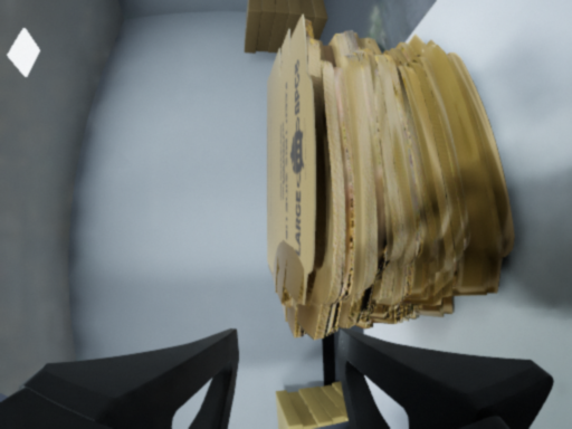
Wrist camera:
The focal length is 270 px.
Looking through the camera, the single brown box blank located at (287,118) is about 9 inches away.
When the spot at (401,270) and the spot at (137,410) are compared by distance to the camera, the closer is the spot at (137,410).
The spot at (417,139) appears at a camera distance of 7 inches.
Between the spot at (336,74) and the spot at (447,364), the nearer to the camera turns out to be the spot at (447,364).
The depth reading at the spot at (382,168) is 6 inches.
